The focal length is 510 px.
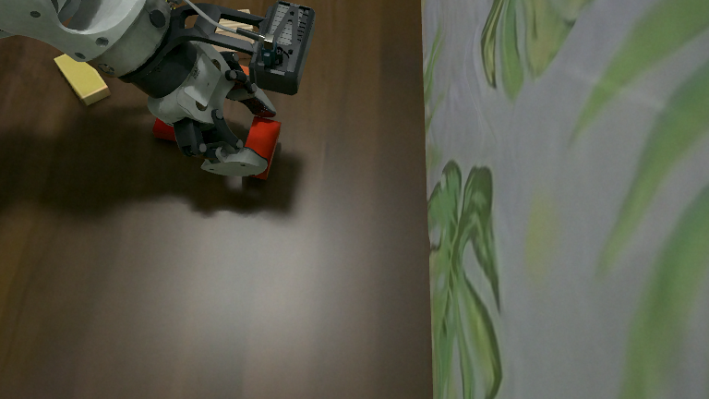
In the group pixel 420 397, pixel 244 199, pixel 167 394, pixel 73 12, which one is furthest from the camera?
pixel 244 199

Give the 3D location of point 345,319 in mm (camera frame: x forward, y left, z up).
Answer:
(505, 9, -117)

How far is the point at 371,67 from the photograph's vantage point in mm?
625

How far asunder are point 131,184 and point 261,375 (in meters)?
0.231

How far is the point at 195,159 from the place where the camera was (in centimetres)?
54.3

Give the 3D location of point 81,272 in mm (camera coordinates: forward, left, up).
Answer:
(481, 255, -69)

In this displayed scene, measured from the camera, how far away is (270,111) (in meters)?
0.518

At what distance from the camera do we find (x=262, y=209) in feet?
1.752

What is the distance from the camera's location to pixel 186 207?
20.54 inches

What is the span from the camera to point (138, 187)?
1.712 feet

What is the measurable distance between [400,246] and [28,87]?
1.402 ft

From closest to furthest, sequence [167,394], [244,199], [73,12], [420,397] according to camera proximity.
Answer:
[73,12], [167,394], [420,397], [244,199]

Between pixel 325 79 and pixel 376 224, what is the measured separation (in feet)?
0.615

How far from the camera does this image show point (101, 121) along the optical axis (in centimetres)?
54.2

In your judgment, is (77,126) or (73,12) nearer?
(73,12)

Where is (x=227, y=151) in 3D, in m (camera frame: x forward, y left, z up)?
(0.465, 0.115, 0.043)

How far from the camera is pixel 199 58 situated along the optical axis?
433 mm

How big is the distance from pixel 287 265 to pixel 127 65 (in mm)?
237

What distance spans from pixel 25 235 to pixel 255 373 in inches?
9.99

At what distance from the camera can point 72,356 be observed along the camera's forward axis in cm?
45.4

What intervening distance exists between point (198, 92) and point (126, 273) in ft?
0.625
